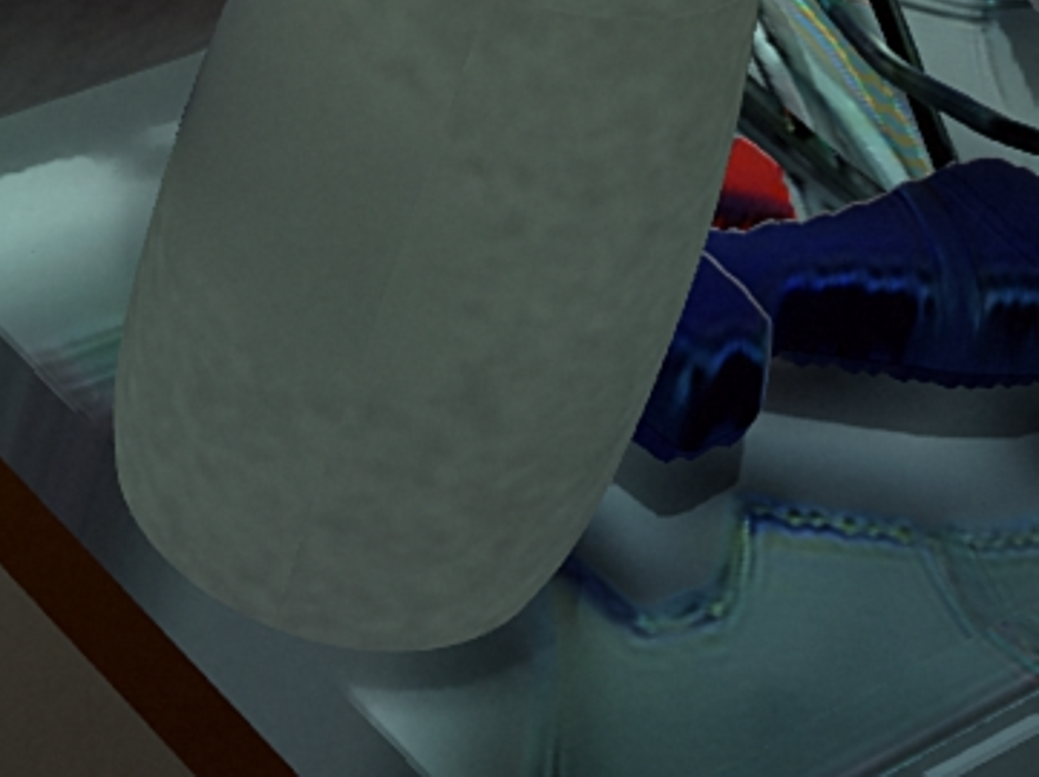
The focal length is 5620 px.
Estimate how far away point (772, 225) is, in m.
0.968
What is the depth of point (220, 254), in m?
0.857
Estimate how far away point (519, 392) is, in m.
0.850
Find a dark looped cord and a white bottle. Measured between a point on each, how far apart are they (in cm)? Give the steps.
Dark looped cord: at (896, 58), depth ≈ 99.9 cm
White bottle: at (531, 251), depth ≈ 83.4 cm
Difference across the image ≈ 8.6 cm
Depth difference = 99.9 - 83.4 = 16.5 cm
Total distance = √(difference across the image² + depth difference²) = √(8.6² + 16.5²) = 18.6 cm
